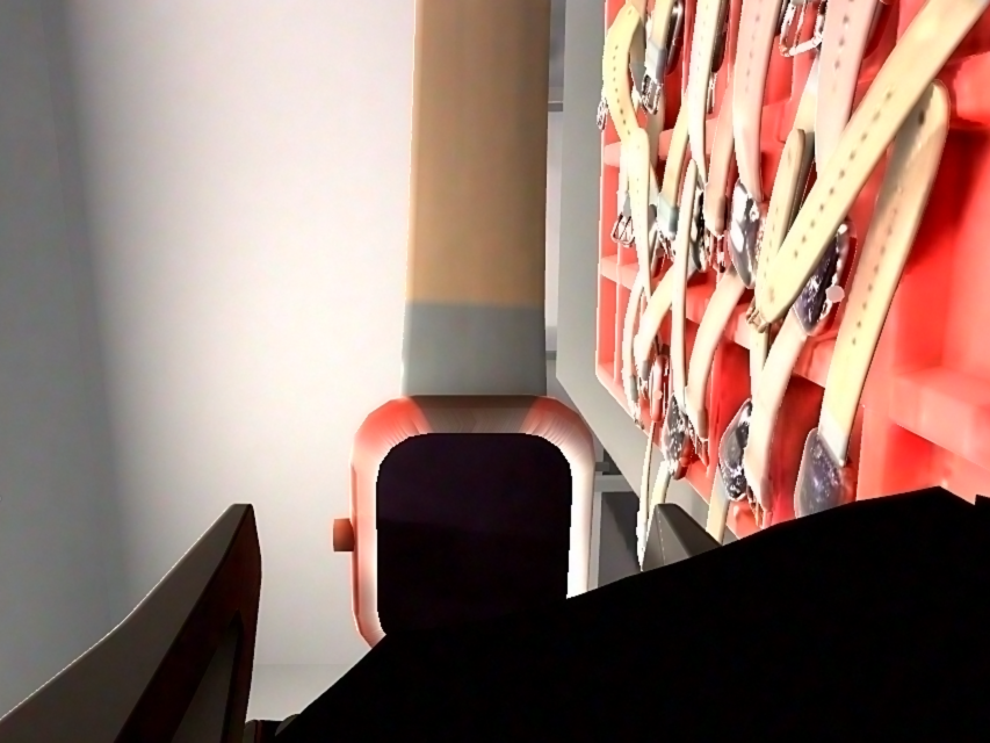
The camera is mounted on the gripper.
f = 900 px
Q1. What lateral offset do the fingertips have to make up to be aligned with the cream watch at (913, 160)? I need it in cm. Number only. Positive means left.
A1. -12.9

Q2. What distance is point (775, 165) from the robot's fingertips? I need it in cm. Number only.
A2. 31.3

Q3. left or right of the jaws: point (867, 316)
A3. right

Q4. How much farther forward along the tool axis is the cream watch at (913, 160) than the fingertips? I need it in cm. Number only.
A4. 13.9

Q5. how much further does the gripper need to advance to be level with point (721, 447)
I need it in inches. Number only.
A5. 8.7

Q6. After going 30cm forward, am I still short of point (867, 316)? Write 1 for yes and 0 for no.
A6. 0

